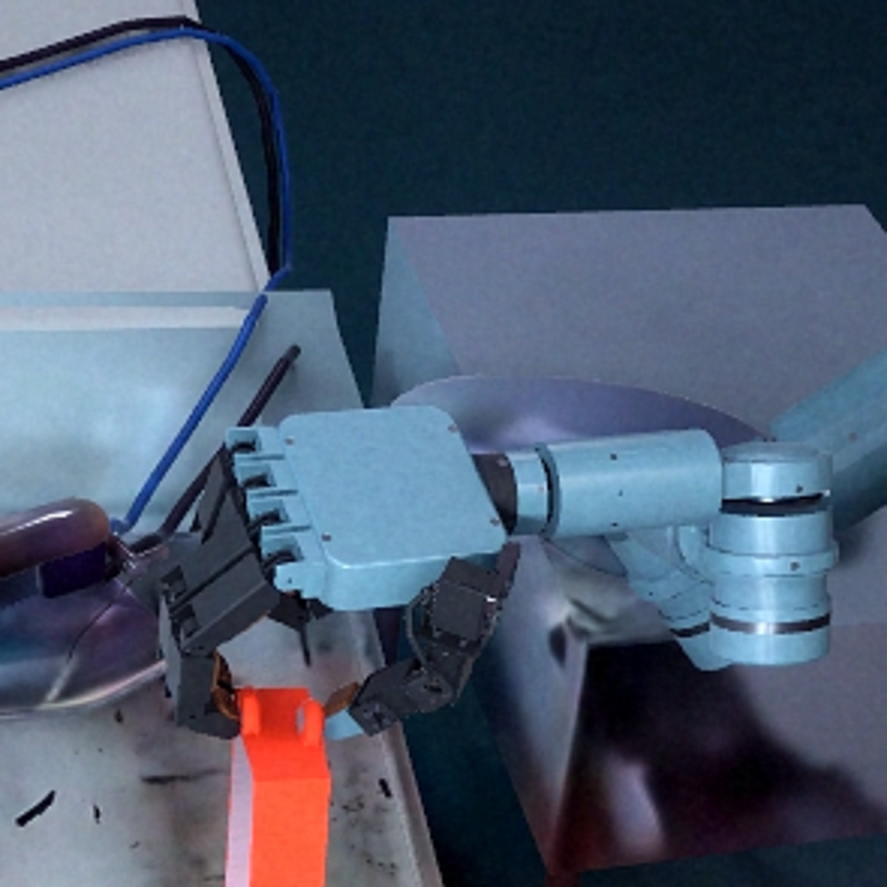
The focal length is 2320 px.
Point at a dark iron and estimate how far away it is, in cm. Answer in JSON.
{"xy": [97, 644], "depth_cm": 154.6}
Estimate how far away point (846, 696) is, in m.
1.790
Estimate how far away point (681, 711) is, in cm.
174.3
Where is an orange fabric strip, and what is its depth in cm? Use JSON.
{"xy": [287, 834], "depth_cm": 110.0}
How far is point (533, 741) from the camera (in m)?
1.822
